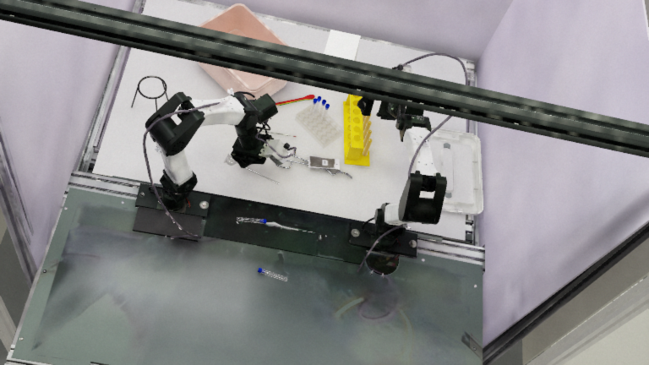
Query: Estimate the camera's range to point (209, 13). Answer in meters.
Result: About 2.53 meters
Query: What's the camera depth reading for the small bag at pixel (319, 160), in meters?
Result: About 2.29 meters
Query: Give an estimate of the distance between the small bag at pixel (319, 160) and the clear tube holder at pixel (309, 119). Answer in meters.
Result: About 0.14 meters
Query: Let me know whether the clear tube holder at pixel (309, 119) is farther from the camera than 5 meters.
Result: No
